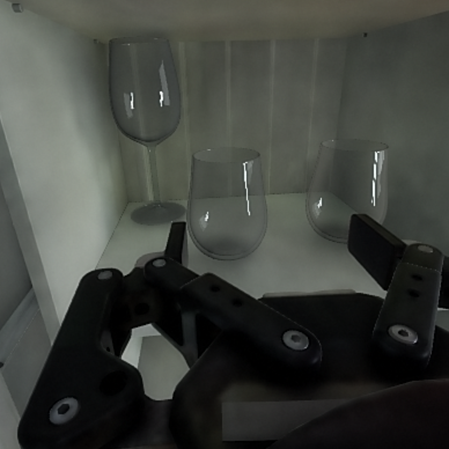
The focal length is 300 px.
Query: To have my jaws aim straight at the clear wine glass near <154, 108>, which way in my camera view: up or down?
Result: Up.
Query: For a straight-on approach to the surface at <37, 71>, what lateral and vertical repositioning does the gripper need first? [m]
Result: Left by 0.156 metres, up by 0.083 metres.
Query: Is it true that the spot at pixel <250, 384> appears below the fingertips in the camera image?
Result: Yes.
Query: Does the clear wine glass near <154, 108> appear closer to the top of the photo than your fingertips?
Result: Yes.
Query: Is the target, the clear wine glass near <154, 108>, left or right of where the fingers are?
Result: Left.
